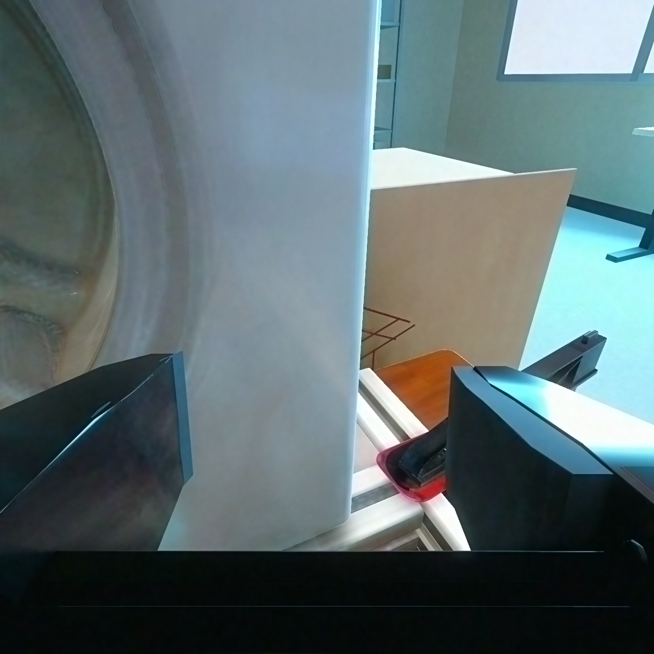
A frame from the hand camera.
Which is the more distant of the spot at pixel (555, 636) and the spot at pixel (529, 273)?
The spot at pixel (529, 273)
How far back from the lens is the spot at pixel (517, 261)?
~468 millimetres
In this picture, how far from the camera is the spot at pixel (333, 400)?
~168 millimetres
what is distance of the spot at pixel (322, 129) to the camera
~115 millimetres
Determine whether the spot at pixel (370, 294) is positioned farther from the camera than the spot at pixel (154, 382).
Yes
